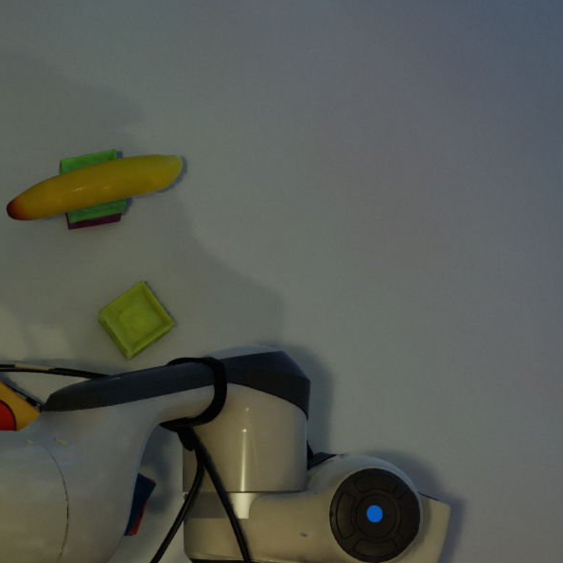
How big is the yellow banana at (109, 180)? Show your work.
Physical size ≈ 17.3 cm
Edges: (6, 206), (182, 163)
Size in the image = √((182 − 6)² + (206 − 163)²) = 181 px
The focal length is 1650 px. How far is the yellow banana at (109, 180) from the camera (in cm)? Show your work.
Depth = focal length × physical size / size in the image = 1650 × 17.3 / 181 = 157.7 cm
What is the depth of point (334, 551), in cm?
119.5
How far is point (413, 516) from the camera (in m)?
1.206
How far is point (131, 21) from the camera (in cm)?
171.6
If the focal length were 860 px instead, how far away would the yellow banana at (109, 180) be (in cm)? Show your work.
Depth = focal length × physical size / size in the image = 860 × 17.3 / 181 = 82.2 cm
